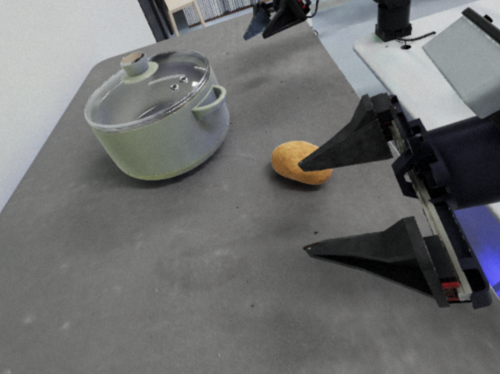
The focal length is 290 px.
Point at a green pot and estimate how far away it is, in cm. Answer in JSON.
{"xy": [197, 131], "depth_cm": 48.2}
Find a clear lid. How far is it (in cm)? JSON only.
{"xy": [153, 88], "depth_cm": 46.7}
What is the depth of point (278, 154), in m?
0.444
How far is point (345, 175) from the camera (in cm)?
43.9
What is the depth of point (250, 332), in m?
0.328
